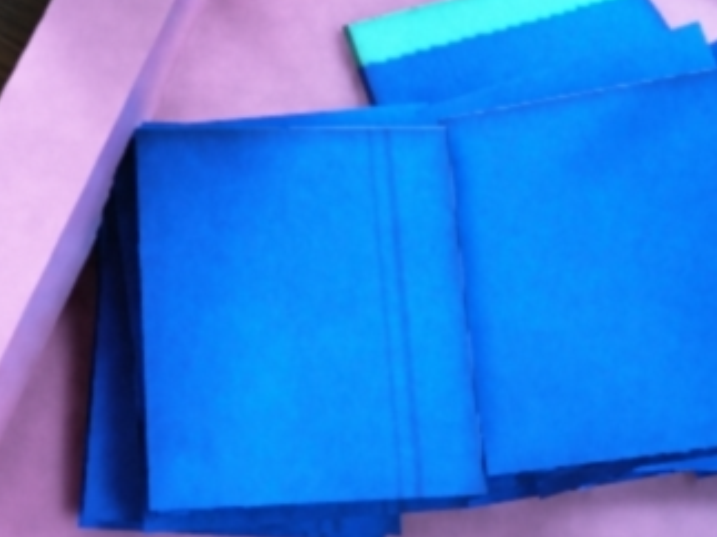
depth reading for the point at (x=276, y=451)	273 mm
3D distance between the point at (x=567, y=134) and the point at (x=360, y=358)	71 mm
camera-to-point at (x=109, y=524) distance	295 mm
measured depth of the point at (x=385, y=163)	298 mm
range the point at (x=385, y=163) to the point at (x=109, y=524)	104 mm
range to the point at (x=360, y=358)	283 mm
